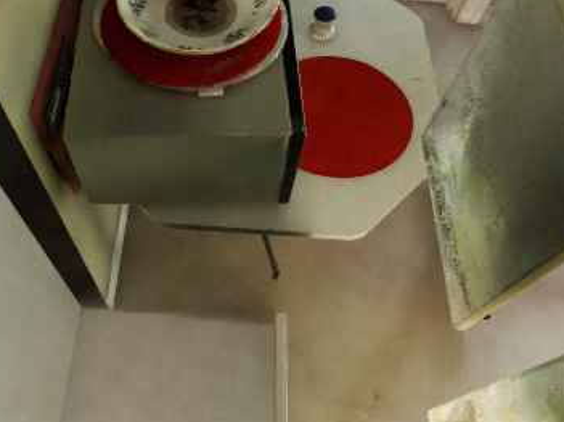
**Figure out whether the point at (x=365, y=26) or the point at (x=166, y=117) is nearer the camera.**
the point at (x=166, y=117)

**what depth is the point at (x=267, y=194) at**
48.1 inches

**Looking at this photo, is the point at (x=135, y=140) farther from the camera than the point at (x=110, y=230)?**
no

**what is distance of the point at (x=174, y=89) to the camera**
40.2 inches

**Camera distance of the point at (x=108, y=39)?**
41.4 inches

**What's the straight distance from the point at (x=110, y=230) over to the point at (x=108, y=39)?**
33.9 inches

**Using depth, how far is the point at (x=135, y=140) from the point at (x=365, y=26)?**
33.6 inches

